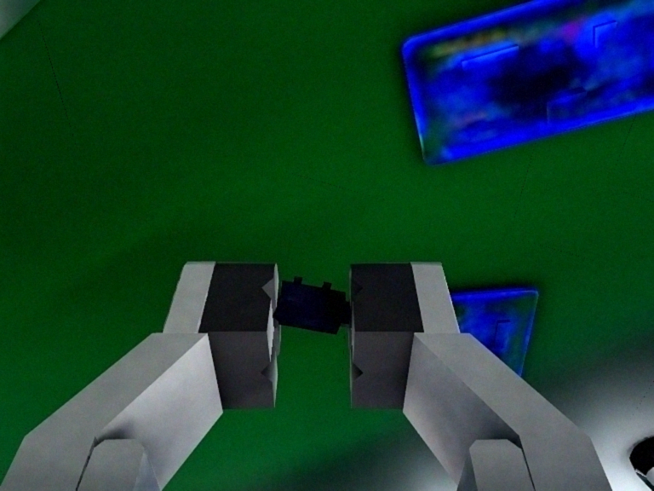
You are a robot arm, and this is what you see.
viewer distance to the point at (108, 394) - 65 millimeters
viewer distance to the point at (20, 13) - 100 millimeters
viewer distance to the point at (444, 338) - 73 millimeters
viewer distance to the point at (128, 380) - 67 millimeters
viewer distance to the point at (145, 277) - 145 millimeters
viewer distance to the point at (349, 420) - 189 millimeters
